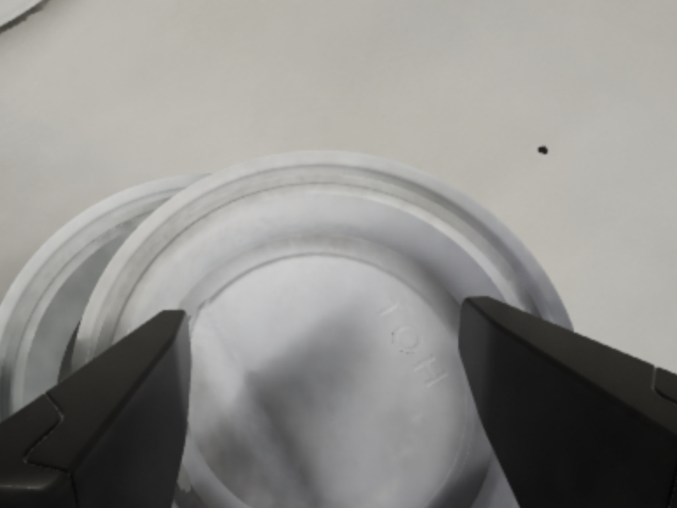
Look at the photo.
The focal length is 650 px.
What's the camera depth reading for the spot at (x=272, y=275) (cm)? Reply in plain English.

About 14.0 centimeters from the camera.

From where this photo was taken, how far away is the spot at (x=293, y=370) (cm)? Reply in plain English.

Close to 13.2 centimeters.

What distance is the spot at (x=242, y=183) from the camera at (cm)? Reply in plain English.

The depth is 13.6 centimeters.

